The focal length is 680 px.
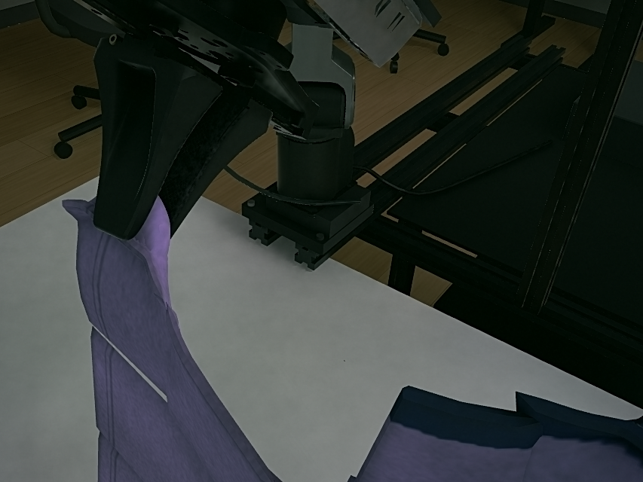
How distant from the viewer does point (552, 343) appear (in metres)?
1.06

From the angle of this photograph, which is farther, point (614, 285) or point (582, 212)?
point (582, 212)

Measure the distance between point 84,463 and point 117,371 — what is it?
12.12 inches

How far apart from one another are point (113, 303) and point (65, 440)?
37.1cm

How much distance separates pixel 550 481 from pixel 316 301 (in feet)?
2.02

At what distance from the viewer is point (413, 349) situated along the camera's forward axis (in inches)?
28.81

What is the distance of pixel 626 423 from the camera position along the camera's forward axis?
0.15m

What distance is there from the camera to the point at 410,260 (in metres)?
0.89

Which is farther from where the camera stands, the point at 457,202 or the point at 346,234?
the point at 457,202

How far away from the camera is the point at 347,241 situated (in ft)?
2.83

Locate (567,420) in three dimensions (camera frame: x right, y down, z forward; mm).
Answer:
(55, 40, 151)

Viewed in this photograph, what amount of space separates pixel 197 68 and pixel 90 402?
0.47 metres

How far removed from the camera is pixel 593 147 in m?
0.64

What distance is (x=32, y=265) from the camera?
0.80m

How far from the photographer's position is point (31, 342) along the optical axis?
2.320 ft

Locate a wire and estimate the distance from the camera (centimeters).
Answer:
[412,192], 92.5 centimeters

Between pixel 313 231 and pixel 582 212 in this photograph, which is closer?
pixel 313 231

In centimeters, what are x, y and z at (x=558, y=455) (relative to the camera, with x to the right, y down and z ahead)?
(5.8, 5.3, 16.6)
